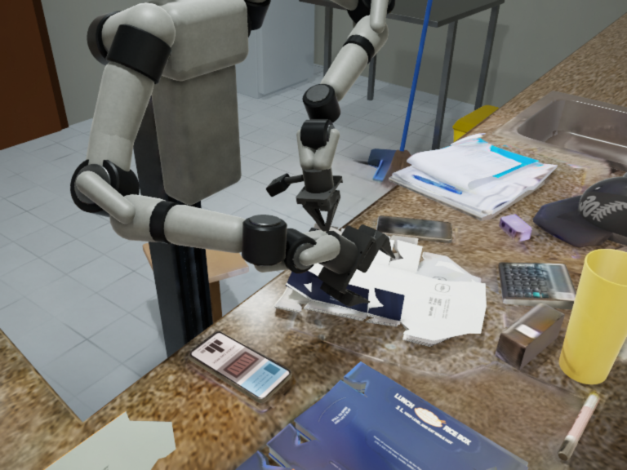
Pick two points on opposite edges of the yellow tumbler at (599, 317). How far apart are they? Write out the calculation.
Actual size ≈ 22.2 cm
Endpoints: (583, 383), (617, 250)
Size in pixels = √((617 - 583)² + (383 - 250)²) = 137 px
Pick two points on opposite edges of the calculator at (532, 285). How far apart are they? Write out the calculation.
Actual size ≈ 13.7 cm
Endpoints: (500, 284), (573, 287)
Size in pixels = √((573 - 500)² + (287 - 284)²) = 73 px
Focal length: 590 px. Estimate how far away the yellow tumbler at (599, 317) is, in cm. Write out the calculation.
Depth = focal length × actual size / size in pixels = 590 × 22.2 / 137 = 95.6 cm
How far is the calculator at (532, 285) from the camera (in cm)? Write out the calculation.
Depth = focal length × actual size / size in pixels = 590 × 13.7 / 73 = 110.7 cm
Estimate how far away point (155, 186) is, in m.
1.37
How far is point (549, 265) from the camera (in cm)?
120.6
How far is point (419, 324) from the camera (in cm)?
104.2
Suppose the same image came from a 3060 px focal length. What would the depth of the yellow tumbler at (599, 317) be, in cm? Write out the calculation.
Depth = focal length × actual size / size in pixels = 3060 × 22.2 / 137 = 495.9 cm
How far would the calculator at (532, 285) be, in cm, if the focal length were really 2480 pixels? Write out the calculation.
Depth = focal length × actual size / size in pixels = 2480 × 13.7 / 73 = 465.4 cm
